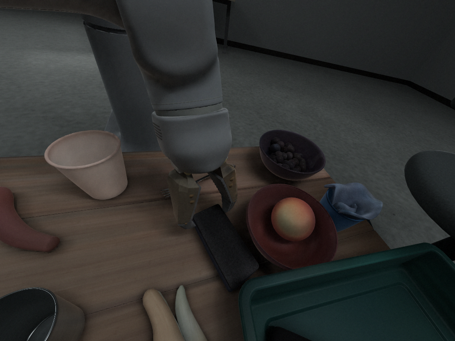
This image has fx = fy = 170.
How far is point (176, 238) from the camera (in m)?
0.275
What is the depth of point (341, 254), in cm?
30.6
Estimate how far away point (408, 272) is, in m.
0.297
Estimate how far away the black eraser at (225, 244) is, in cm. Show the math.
Physical size ~ 12.2 cm
Endpoints: (206, 208), (244, 280)
Apparent size = sqrt((244 - 206)**2 + (280 - 208)**2) = 81 px
Distance = focal length * physical size / apparent size = 170 * 12.2 / 81 = 25.6 cm
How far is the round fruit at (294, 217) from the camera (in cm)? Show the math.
Physical size ~ 7.1 cm
Endpoints: (278, 234), (308, 204)
Apparent size = sqrt((308 - 278)**2 + (234 - 204)**2) = 42 px
Distance = focal length * physical size / apparent size = 170 * 7.1 / 42 = 28.7 cm
